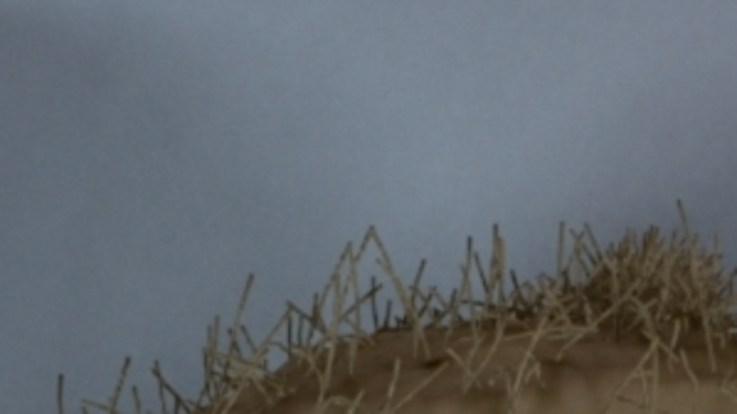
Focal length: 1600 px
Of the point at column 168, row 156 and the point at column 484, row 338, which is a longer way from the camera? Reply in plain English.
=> The more distant is the point at column 168, row 156.
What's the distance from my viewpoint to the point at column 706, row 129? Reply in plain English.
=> Estimated at 6.2 in.
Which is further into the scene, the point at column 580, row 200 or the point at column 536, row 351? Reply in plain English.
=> The point at column 580, row 200 is further away.
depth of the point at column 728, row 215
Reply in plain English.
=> Looks like 6.2 in.
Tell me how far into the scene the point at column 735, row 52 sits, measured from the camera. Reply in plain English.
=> 6.3 in from the camera.
